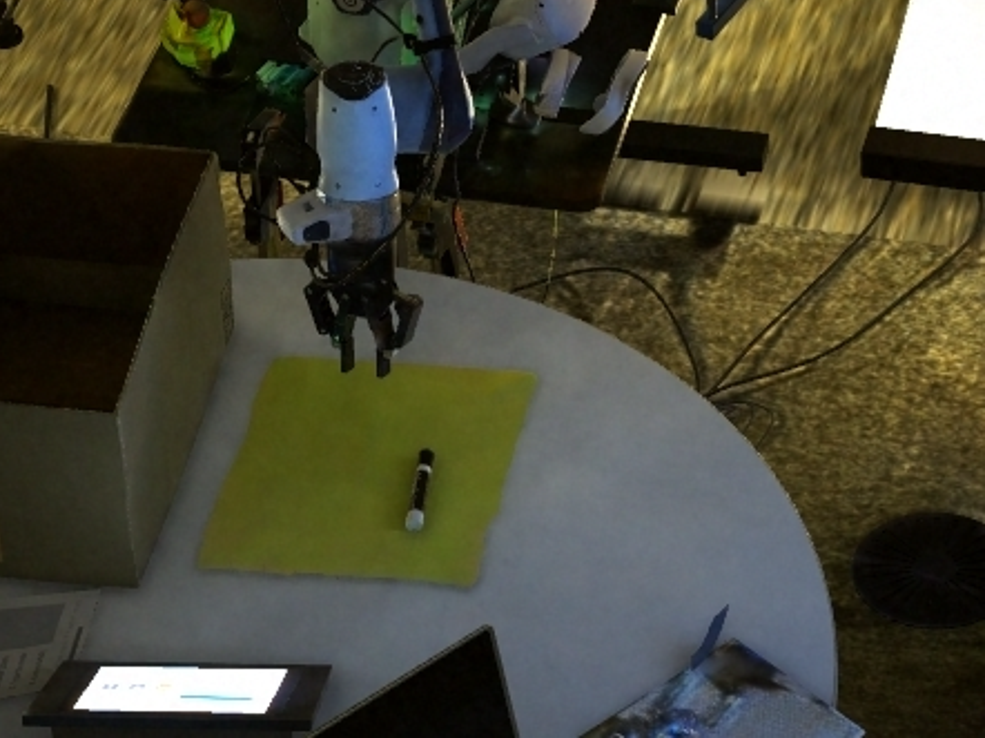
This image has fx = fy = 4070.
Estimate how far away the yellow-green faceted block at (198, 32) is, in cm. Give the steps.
Real span ≈ 9.0 cm
Edge pixels: (198, 0), (198, 73)
Span in pixels = 73 − 0 = 73 px
Depth = focal length × real span ÷ span in pixels = 4070 × 9.0 ÷ 73 = 501.8 cm
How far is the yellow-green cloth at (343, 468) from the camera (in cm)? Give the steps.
Real span ≈ 31.1 cm
Edge pixels: (234, 461), (503, 479)
Span in pixels = √((503 − 234)² + (479 − 461)²) = 270 px
Depth = focal length × real span ÷ span in pixels = 4070 × 31.1 ÷ 270 = 468.8 cm
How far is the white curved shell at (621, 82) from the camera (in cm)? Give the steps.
Real span ≈ 11.2 cm
Edge pixels: (593, 133), (639, 51)
Span in pixels = √((639 − 593)² + (133 − 51)²) = 94 px
Depth = focal length × real span ÷ span in pixels = 4070 × 11.2 ÷ 94 = 484.9 cm
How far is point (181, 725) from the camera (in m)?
4.194
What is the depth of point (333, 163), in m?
4.354
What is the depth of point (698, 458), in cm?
459.6
